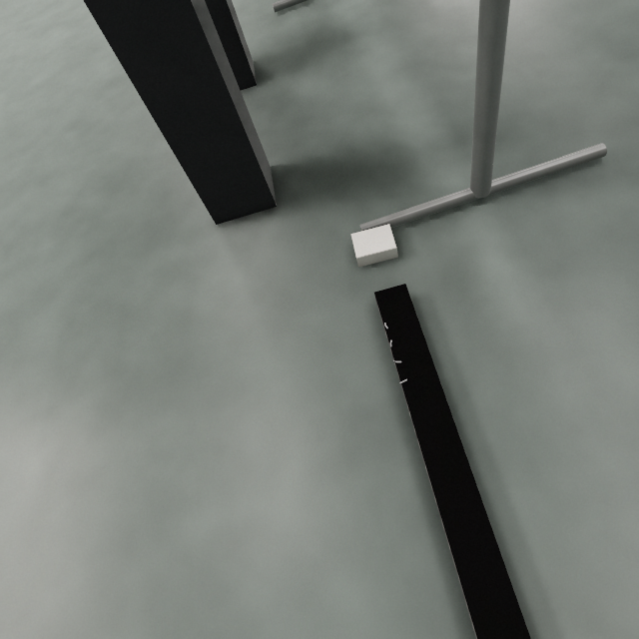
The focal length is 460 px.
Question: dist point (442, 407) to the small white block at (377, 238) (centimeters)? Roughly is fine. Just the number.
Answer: 35

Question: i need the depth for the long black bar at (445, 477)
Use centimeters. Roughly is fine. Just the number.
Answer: 60

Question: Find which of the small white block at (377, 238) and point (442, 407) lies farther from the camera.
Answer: small white block at (377, 238)

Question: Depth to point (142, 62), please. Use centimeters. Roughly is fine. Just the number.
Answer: 72

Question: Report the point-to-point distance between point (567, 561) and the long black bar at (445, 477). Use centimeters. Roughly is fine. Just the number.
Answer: 16

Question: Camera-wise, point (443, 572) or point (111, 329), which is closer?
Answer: point (443, 572)

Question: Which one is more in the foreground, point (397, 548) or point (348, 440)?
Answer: point (397, 548)

